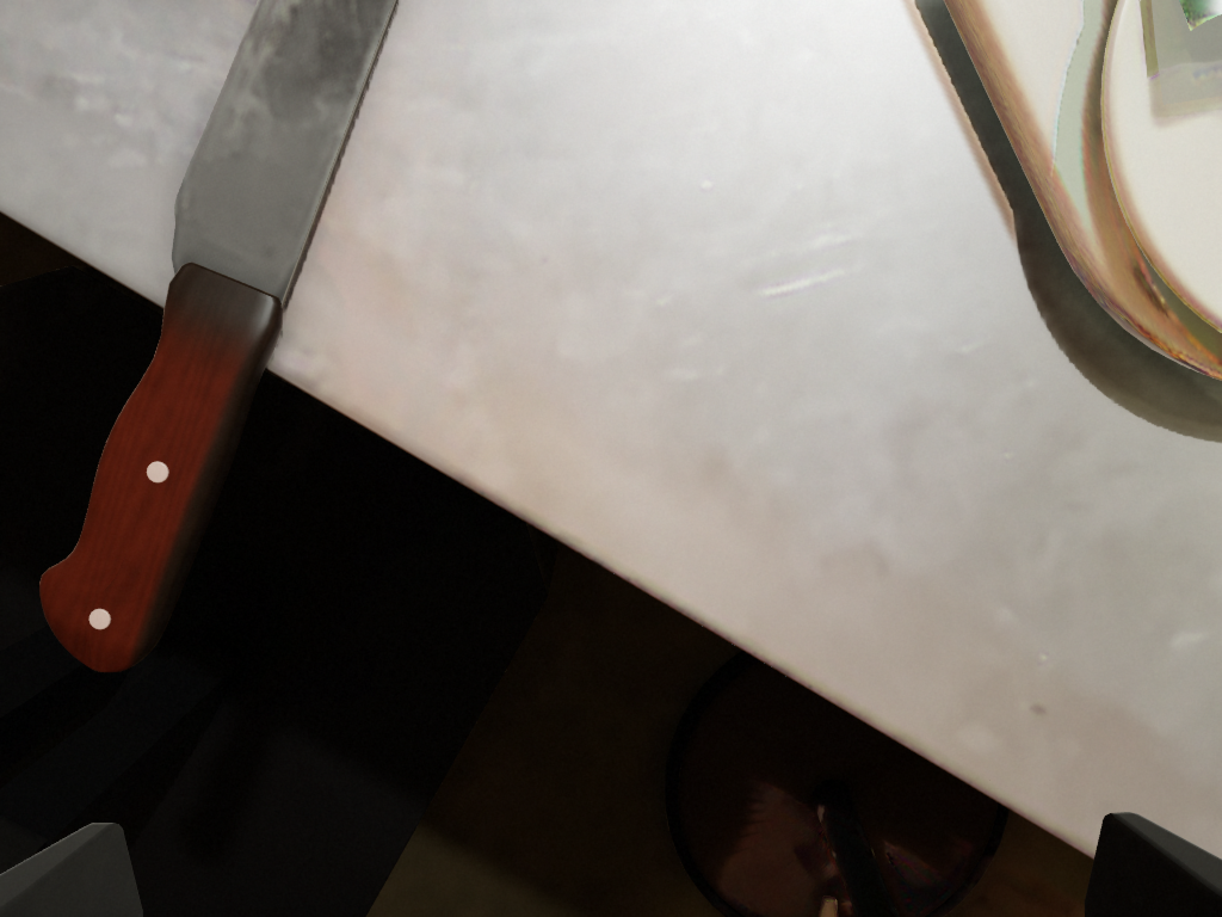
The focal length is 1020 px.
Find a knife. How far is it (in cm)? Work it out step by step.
Position in the image: (283, 100)
Opposite edges: (164, 306), (275, 345)
Apparent size = √((275 − 164)² + (345 − 306)²) = 118 px
True size ≈ 3.0 cm
Distance = focal length × true size / apparent size = 1020 × 3.0 / 118 = 25.9 cm
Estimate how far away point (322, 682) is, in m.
1.01
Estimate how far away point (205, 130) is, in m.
0.28
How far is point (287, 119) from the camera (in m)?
0.28
